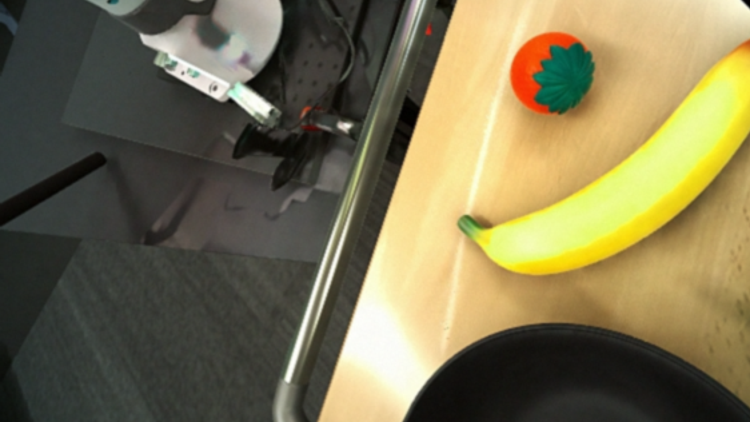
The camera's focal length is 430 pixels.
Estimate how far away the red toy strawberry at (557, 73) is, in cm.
23.0
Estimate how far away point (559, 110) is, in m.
0.24
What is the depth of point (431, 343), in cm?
27.2
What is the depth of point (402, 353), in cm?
28.0
